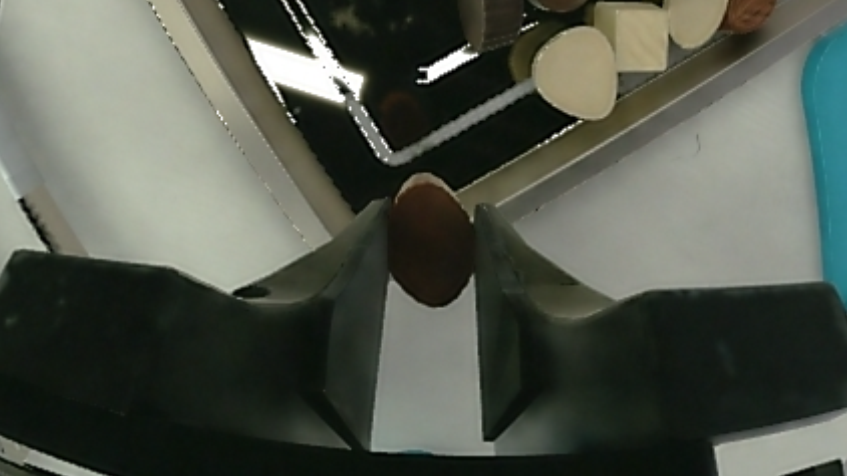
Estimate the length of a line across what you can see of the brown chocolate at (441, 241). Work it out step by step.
True size ~ 2.4 cm
Endpoints: (387, 241), (475, 241)
Size in the image = 475 - 387 = 88 px
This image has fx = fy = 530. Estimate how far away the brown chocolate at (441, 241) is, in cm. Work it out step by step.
Depth = focal length * true size / size in the image = 530 * 2.4 / 88 = 14.5 cm
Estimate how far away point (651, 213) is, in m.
0.227
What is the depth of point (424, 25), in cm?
18.7
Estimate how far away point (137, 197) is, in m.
0.192
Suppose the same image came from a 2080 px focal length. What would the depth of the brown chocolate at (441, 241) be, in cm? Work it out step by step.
Depth = focal length * true size / size in the image = 2080 * 2.4 / 88 = 56.7 cm
